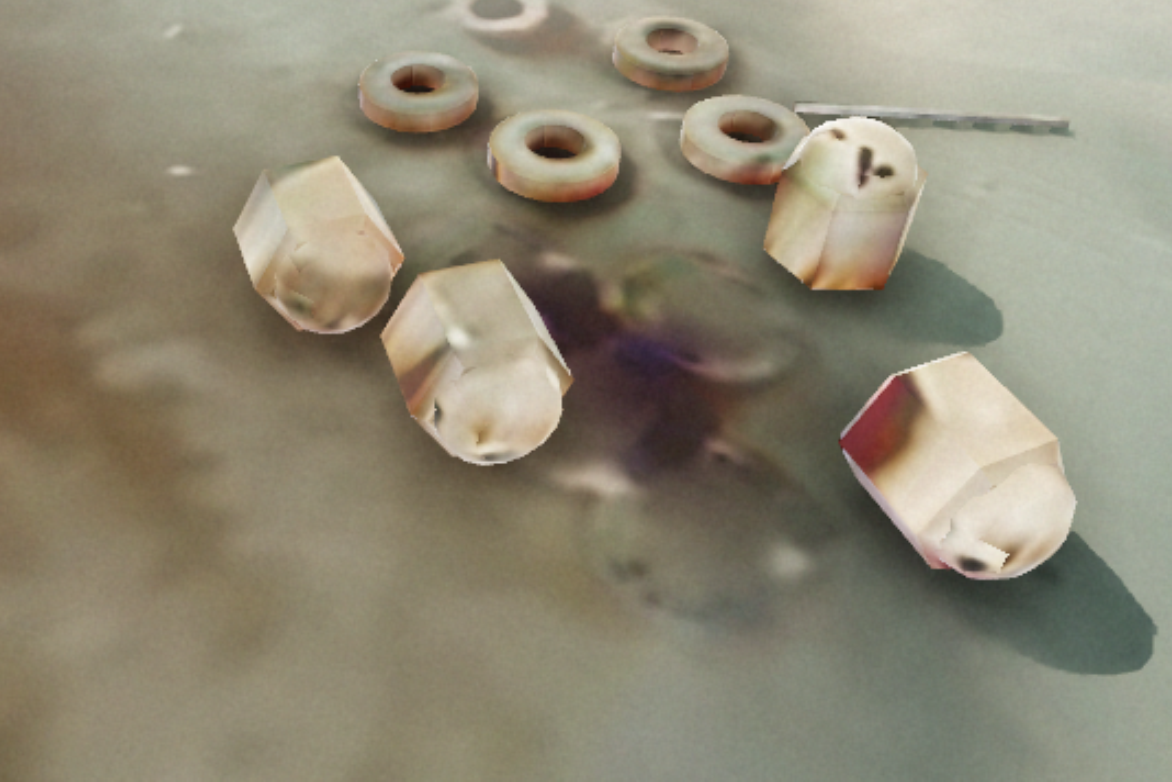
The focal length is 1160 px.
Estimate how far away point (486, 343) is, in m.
0.124
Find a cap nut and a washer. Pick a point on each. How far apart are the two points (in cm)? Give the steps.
Cap nut: at (977, 451), depth ≈ 11.4 cm
Washer: at (729, 117), depth ≈ 18.4 cm
Difference in the image plane ≈ 4.5 cm
Depth difference = 18.4 − 11.4 = 7.0 cm
Distance = √(difference in the image plane² + depth difference²) = √(4.5² + 7.0²) = 8.3 cm
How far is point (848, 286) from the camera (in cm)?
15.6
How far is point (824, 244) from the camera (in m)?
0.151
